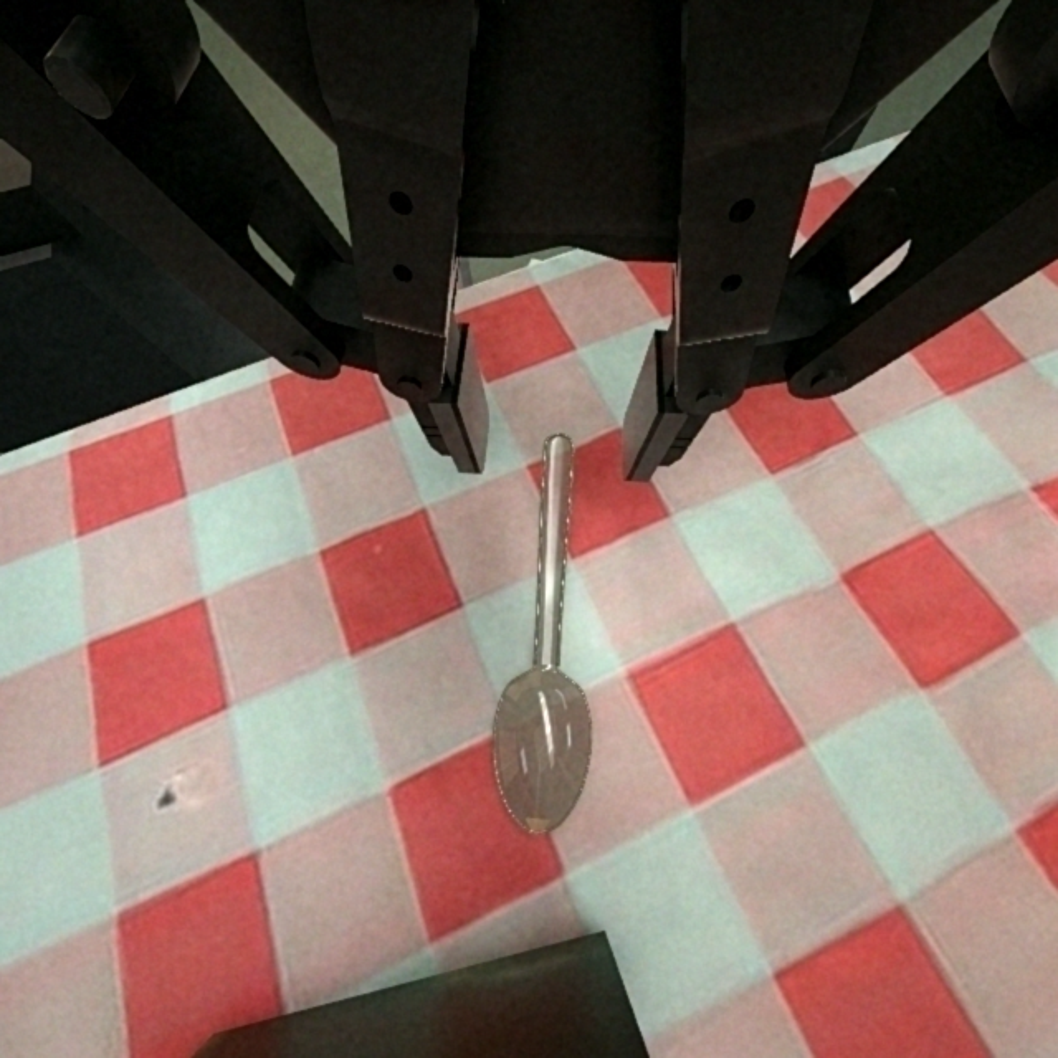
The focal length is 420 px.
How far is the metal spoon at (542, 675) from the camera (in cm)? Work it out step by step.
True size ~ 12.1 cm
Opposite edges: (542, 446), (542, 832)
Size in pixels = 832 - 446 = 386 px
Distance from the camera = focal length * true size / size in pixels = 420 * 12.1 / 386 = 13.2 cm
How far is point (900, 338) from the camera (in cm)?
6.5
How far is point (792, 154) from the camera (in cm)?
4.0
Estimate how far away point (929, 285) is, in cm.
5.6
